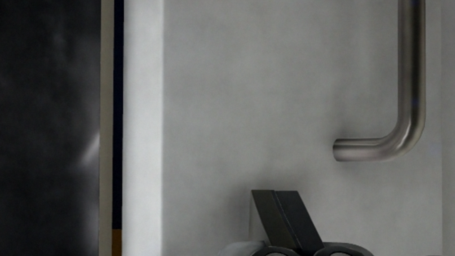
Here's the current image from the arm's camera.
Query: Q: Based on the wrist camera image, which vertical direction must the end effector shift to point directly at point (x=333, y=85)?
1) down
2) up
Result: 2
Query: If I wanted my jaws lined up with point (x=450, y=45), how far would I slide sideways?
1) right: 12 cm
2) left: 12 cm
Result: 1
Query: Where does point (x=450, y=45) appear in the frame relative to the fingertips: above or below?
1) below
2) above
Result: 2
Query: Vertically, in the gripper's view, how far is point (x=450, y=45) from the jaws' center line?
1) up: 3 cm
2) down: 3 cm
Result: 1
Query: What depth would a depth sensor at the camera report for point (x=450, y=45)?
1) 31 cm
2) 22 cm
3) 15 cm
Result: 1
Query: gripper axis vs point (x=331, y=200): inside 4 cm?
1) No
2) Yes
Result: 2
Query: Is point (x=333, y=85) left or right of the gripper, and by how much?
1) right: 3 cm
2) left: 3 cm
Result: 1
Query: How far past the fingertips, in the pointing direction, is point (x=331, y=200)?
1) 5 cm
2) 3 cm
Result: 2
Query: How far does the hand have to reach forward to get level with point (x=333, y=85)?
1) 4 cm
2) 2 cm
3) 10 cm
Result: 1
